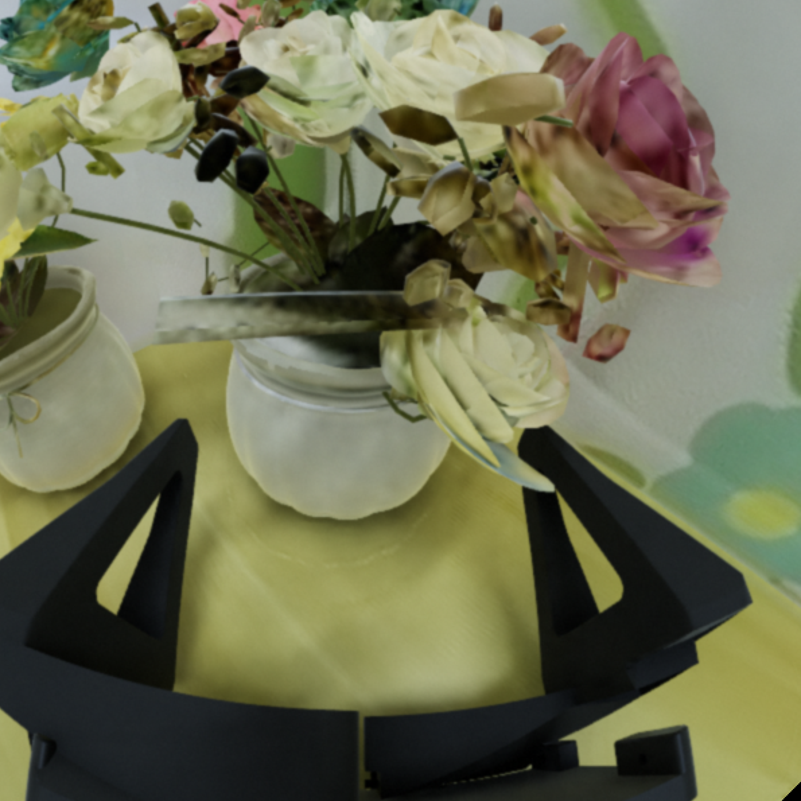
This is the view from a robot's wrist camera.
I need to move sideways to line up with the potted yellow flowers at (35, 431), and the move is 12.6 cm left.
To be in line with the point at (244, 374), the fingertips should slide 3.7 cm left.
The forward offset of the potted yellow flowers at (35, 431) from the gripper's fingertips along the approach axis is 0.5 cm.
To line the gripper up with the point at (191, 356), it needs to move 9.6 cm left.
